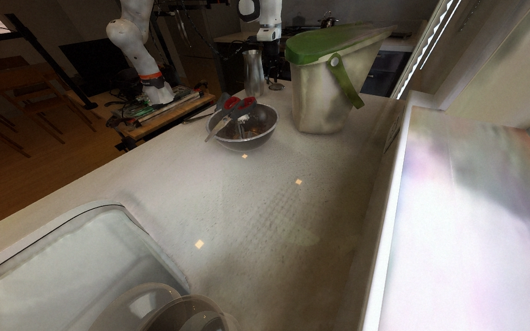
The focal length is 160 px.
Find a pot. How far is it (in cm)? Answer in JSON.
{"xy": [330, 23], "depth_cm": 165.9}
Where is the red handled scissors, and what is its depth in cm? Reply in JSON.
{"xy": [235, 108], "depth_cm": 44.2}
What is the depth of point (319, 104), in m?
0.396
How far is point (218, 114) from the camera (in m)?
0.464
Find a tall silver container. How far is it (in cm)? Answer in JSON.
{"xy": [253, 64], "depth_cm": 60.6}
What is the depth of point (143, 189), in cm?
37.1
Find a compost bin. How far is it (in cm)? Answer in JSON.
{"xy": [334, 75], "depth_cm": 33.1}
